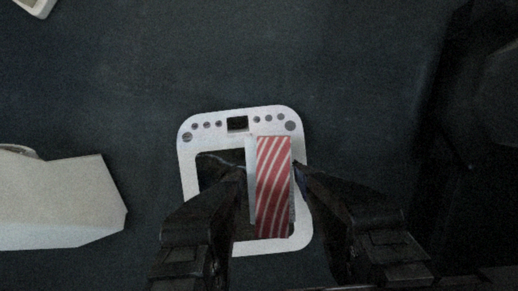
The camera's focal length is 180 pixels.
fingertip distance (the white knife block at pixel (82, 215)) (mm)	217
